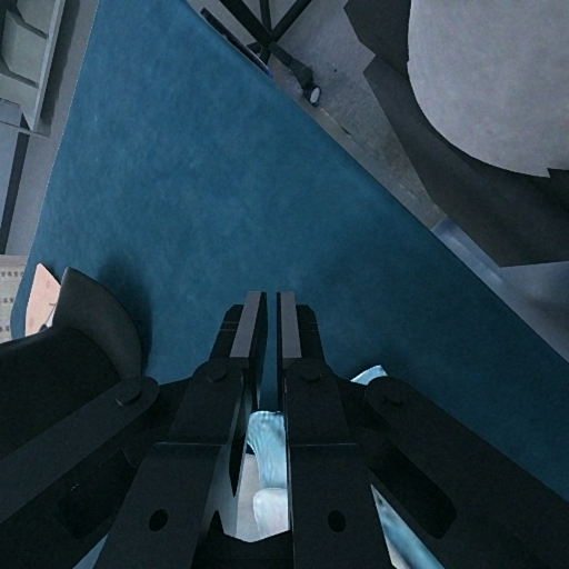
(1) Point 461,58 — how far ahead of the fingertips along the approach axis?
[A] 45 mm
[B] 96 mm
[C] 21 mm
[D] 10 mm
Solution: [C] 21 mm
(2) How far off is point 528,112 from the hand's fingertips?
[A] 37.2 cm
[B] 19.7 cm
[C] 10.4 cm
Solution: [C] 10.4 cm
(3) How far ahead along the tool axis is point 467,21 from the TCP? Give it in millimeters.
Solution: 12 mm
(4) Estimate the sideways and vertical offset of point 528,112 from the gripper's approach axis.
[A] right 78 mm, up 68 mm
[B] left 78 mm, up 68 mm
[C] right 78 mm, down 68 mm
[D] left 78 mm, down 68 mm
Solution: [A] right 78 mm, up 68 mm
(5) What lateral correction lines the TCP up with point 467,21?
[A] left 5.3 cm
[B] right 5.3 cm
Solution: [B] right 5.3 cm
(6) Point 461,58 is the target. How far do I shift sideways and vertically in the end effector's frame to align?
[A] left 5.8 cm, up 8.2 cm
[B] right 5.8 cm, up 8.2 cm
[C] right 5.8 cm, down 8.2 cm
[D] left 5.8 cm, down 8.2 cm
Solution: [B] right 5.8 cm, up 8.2 cm
